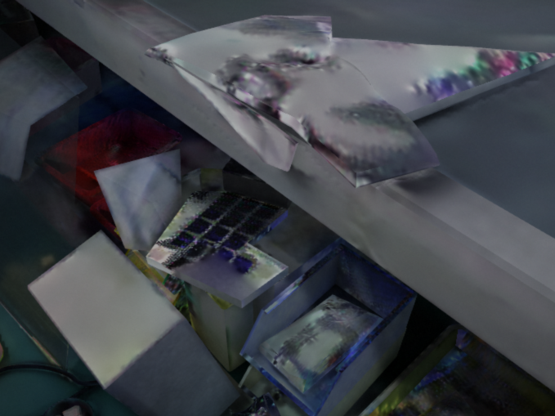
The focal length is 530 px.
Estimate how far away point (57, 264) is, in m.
0.50
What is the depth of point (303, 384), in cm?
59.0
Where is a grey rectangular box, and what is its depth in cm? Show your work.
Location: (126, 311)
Edge pixels: (98, 382), (184, 316)
Apparent span = √((184 - 98)² + (382 - 316)²) = 108 px
Real span ≈ 8.6 cm
Distance = focal length · real span / apparent span = 530 · 8.6 / 108 = 42.2 cm
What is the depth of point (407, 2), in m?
0.46
